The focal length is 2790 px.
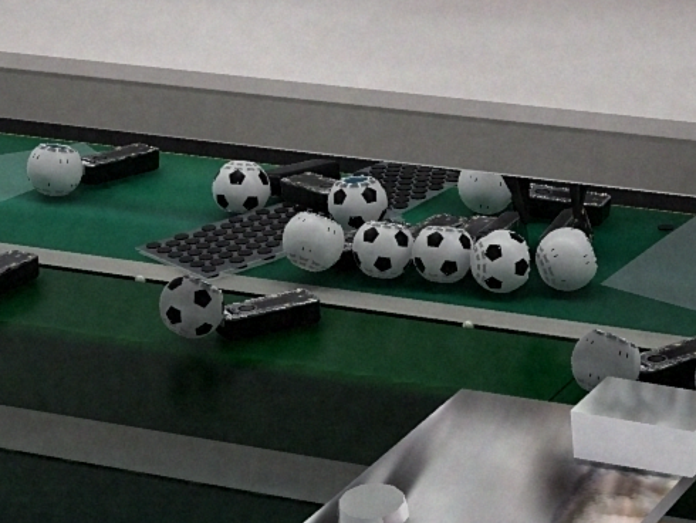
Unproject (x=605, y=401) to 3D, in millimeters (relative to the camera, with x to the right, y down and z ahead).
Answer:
(161, 87, 1737)

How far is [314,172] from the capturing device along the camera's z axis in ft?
10.68

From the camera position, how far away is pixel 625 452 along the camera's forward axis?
1716 millimetres

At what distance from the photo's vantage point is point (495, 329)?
2.84m

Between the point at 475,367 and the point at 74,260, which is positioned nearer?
the point at 475,367

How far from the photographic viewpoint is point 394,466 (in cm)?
174.5

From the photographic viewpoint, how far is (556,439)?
1.77 metres

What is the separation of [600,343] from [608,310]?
0.857 ft

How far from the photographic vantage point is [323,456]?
2.56m

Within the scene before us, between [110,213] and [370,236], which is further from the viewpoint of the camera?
[110,213]

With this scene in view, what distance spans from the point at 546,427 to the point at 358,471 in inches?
29.24

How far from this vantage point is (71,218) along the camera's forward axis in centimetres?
322.7

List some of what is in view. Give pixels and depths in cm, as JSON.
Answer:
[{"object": "clear plastic sheet", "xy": [689, 280], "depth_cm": 293.5}, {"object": "soccer ball fan", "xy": [179, 297], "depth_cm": 279.4}]

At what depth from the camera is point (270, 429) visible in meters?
2.62

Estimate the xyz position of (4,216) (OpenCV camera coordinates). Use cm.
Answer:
(-39.7, -5.2, 324.2)

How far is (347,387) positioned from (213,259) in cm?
37.9

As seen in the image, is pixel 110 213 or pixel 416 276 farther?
pixel 110 213

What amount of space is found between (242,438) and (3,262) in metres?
0.52
